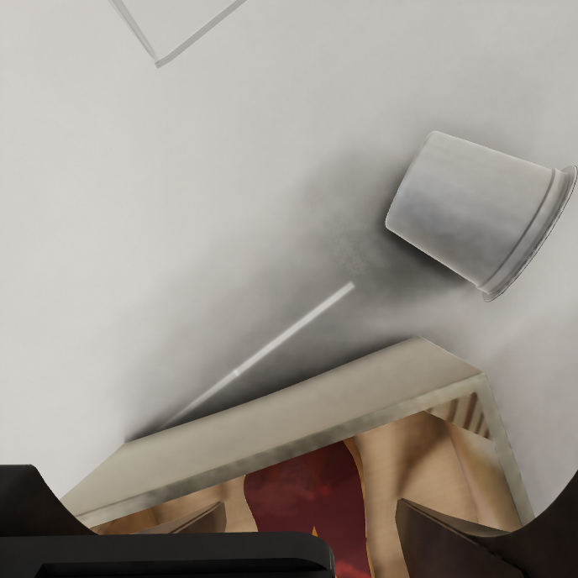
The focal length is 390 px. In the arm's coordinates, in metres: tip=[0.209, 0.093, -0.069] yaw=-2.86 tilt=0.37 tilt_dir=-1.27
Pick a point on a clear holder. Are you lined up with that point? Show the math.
Clear holder: at (182, 15)
Where the gripper would land: (311, 498)
Offset right in the picture: about -0.044 m
Offset up in the picture: about 0.185 m
Picture right, in the arm's axes = (cos(yaw), sin(yaw)) = (cos(-2.86), sin(-2.86)) = (-0.961, -0.278)
Picture up, in the arm's axes = (-sin(yaw), cos(yaw)) = (0.278, -0.961)
Move = offset right * picture right + offset up * picture up = -0.044 * (-0.961, -0.278) + 0.185 * (0.278, -0.961) = (0.094, -0.166) m
Goal = tip + move = (0.209, 0.093) + (0.094, -0.166) = (0.303, -0.073) m
Distance to move = sqrt(0.094^2 + (-0.166)^2) = 0.191 m
Lined up (within 0.02 m)? 0.191 >= 0.02, so no
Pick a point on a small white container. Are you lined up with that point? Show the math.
Small white container: at (449, 204)
Where the gripper would land: (311, 498)
Offset right in the picture: about 0.044 m
Offset up in the picture: about 0.112 m
Picture right, in the arm's axes = (cos(yaw), sin(yaw)) = (cos(-2.86), sin(-2.86)) = (-0.961, -0.278)
Picture up, in the arm's axes = (-sin(yaw), cos(yaw)) = (0.278, -0.961)
Move = offset right * picture right + offset up * picture up = 0.044 * (-0.961, -0.278) + 0.112 * (0.278, -0.961) = (-0.011, -0.120) m
Goal = tip + move = (0.209, 0.093) + (-0.011, -0.120) = (0.198, -0.027) m
Distance to move = sqrt((-0.011)^2 + (-0.120)^2) = 0.121 m
Lined up (within 0.02 m)? 0.121 >= 0.02, so no
